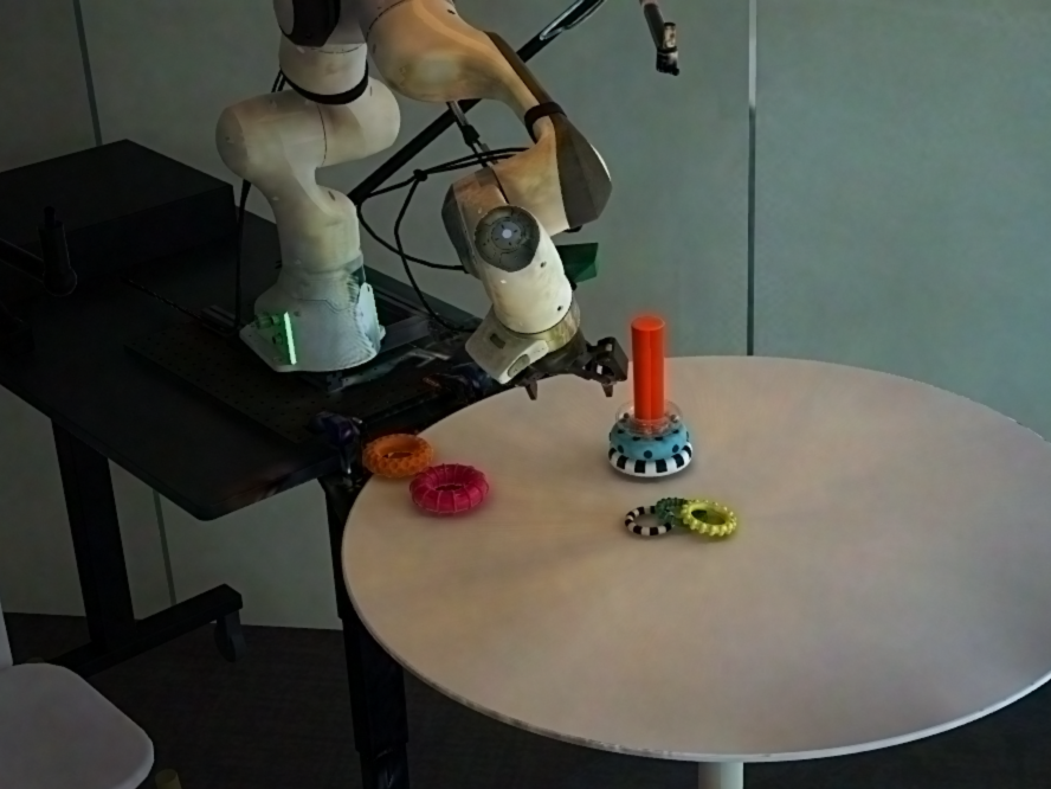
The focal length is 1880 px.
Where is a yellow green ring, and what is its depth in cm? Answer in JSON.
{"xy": [713, 528], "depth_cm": 219.9}
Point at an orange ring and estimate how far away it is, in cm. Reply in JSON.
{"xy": [374, 463], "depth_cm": 236.1}
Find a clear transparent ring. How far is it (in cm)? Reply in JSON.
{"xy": [629, 428], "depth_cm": 232.4}
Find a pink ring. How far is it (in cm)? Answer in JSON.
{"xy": [426, 493], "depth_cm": 227.6}
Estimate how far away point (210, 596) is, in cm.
381.4
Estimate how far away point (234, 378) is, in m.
2.709
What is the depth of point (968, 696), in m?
1.927
